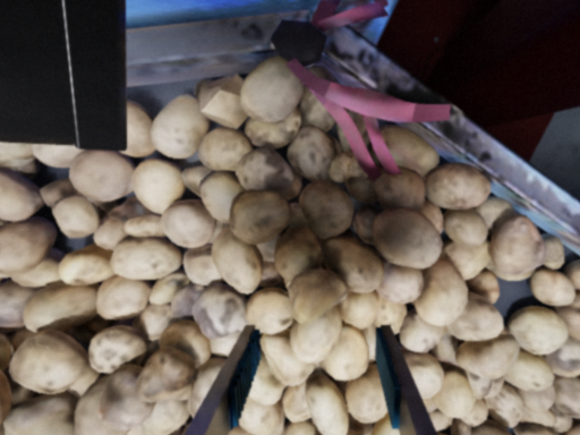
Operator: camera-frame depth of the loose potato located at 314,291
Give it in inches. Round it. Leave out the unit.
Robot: 8
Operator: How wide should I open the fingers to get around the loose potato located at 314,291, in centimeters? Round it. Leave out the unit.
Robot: 4
